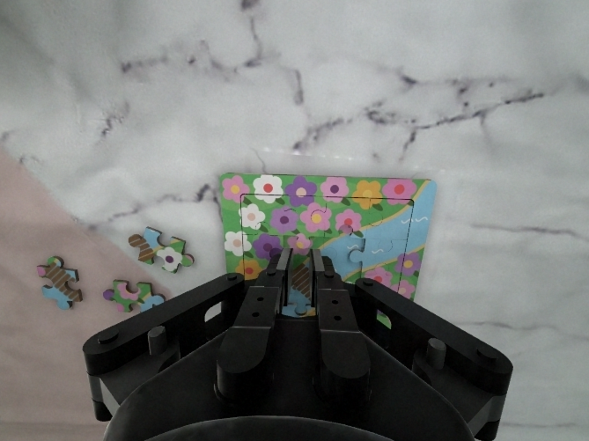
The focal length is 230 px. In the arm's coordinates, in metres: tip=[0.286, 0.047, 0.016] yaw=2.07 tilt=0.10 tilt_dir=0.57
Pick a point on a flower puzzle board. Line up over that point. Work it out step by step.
Flower puzzle board: at (275, 183)
Going straight down, the gripper lands at: (301, 251)
Offset right in the picture ≈ -0.020 m
Offset up in the picture ≈ 0.052 m
Picture right, in the arm's axes = (cos(yaw), sin(yaw)) = (cos(2.07), sin(2.07)) = (-0.479, 0.878)
Picture up, in the arm's axes = (-sin(yaw), cos(yaw)) = (-0.878, -0.479)
Move = offset right · picture right + offset up · picture up = -0.020 · (-0.479, 0.878) + 0.052 · (-0.878, -0.479) = (-0.036, -0.042) m
Goal = tip + move = (0.286, 0.047) + (-0.036, -0.042) = (0.250, 0.005) m
Distance to move = √((-0.036)² + (-0.042)²) = 0.055 m
Lined up to begin with (within 0.02 m)? 0.055 ≥ 0.02, so no
